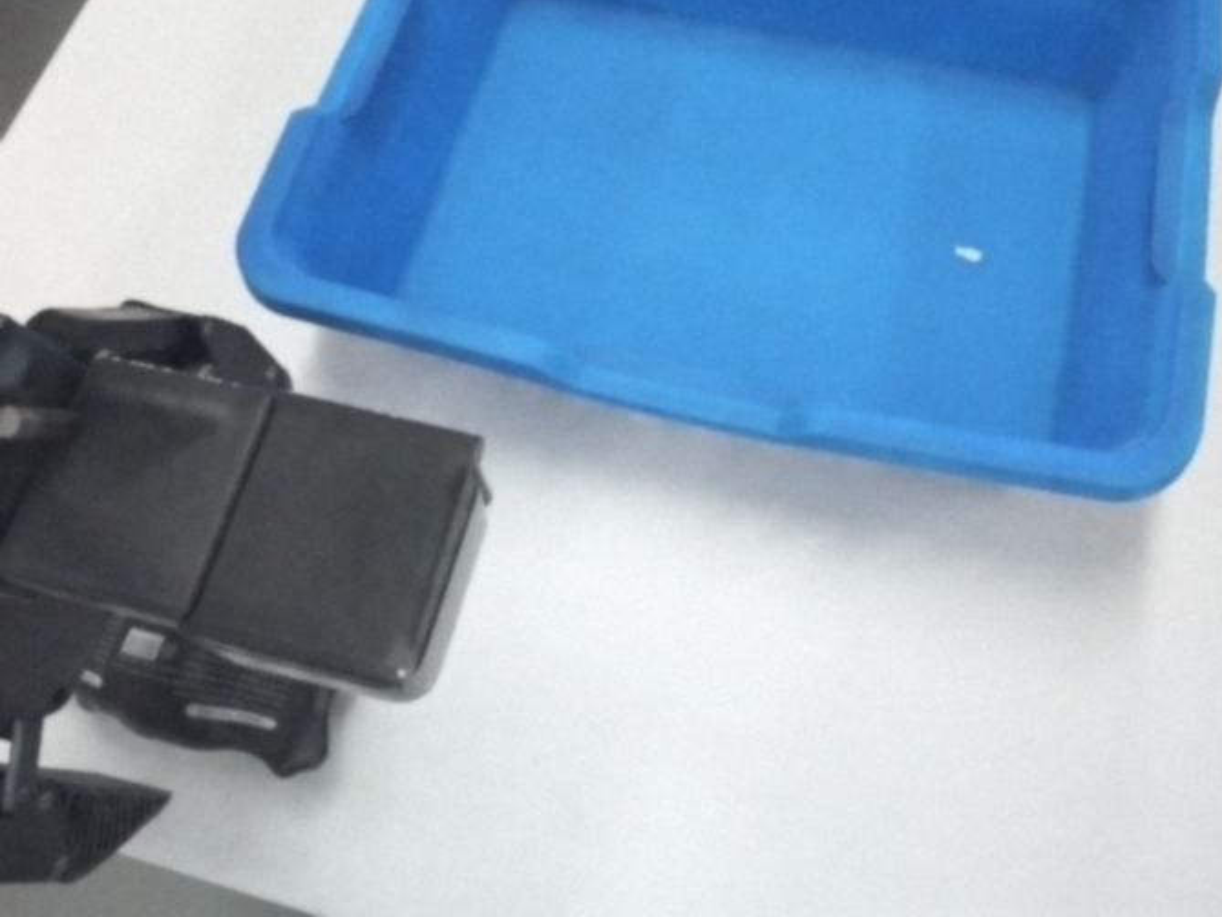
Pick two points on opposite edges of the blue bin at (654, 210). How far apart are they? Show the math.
Actual span ~ 31.9 cm
Opposite edges: (332, 67), (1208, 219)
Span in pixels = sqrt((1208 - 332)**2 + (219 - 67)**2) = 889 px
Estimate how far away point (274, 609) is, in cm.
17.2
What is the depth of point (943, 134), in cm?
45.8
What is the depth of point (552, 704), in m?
0.369
